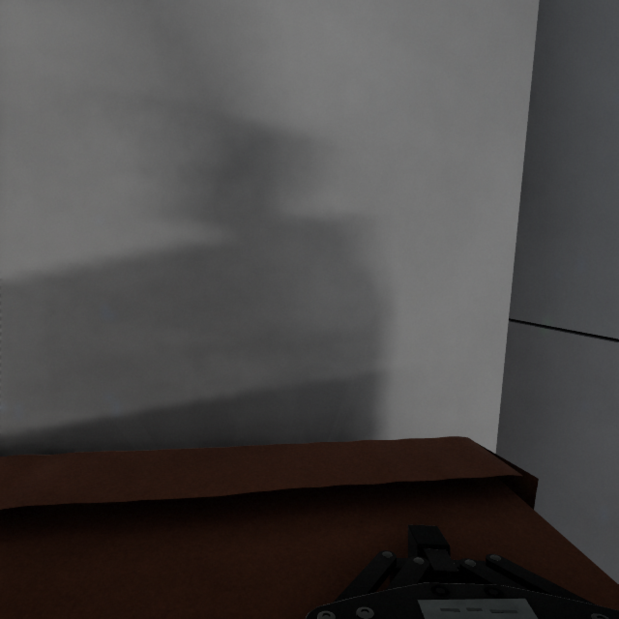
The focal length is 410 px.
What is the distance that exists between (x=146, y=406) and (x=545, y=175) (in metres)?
0.45

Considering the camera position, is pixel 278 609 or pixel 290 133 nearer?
pixel 278 609

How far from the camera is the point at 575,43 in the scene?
391mm

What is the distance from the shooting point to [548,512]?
50.7 cm

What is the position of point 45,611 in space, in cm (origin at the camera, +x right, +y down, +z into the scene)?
(-8.9, 10.3, 14.0)

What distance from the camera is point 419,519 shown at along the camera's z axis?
7.76 inches

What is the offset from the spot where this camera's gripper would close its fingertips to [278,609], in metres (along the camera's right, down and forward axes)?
(-0.056, 0.010, -0.026)

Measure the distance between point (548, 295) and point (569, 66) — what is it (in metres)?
0.23

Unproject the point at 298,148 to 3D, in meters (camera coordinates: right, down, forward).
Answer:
(-0.008, -0.115, 0.294)

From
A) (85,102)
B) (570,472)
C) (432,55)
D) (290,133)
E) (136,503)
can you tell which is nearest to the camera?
(136,503)

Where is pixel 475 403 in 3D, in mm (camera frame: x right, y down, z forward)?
(179, 102, 446)

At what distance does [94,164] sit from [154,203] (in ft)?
0.12

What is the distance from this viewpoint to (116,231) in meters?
0.24

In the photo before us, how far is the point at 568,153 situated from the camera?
41.7 centimetres

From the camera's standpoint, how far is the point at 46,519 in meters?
0.19

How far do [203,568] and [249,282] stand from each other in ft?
0.58

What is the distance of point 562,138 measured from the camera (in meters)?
0.42

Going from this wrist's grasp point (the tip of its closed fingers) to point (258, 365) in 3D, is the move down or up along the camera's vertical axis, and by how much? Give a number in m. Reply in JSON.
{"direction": "up", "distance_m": 0.054}

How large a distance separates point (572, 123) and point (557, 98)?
0.101ft

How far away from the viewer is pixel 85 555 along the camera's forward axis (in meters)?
0.17

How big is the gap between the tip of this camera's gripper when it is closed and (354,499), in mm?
46

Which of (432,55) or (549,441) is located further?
(549,441)

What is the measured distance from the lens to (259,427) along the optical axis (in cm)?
31.4

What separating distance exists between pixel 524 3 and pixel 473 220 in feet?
0.68

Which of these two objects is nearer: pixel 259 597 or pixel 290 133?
pixel 259 597

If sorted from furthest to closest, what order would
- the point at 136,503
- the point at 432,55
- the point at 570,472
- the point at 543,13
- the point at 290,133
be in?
the point at 570,472 → the point at 543,13 → the point at 432,55 → the point at 290,133 → the point at 136,503

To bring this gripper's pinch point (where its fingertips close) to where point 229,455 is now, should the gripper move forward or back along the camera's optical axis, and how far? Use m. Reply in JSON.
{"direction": "forward", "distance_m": 0.062}
